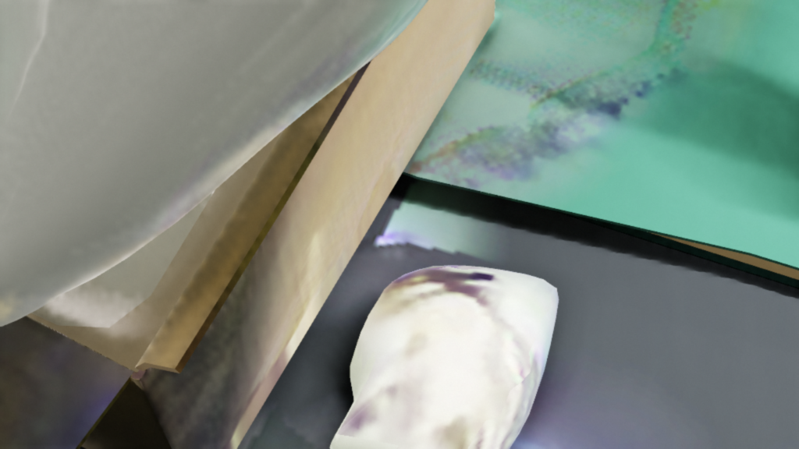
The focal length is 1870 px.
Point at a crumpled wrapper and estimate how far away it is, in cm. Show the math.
Position in the image: (420, 355)
Opposite edges: (357, 343), (537, 388)
Size in pixels = √((537 - 357)² + (388 - 343)²) = 186 px
Real size ≈ 8.4 cm
Depth = focal length × real size / size in pixels = 1870 × 8.4 / 186 = 84.5 cm
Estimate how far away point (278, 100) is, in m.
0.595
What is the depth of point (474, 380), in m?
0.819
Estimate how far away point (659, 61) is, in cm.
93.0
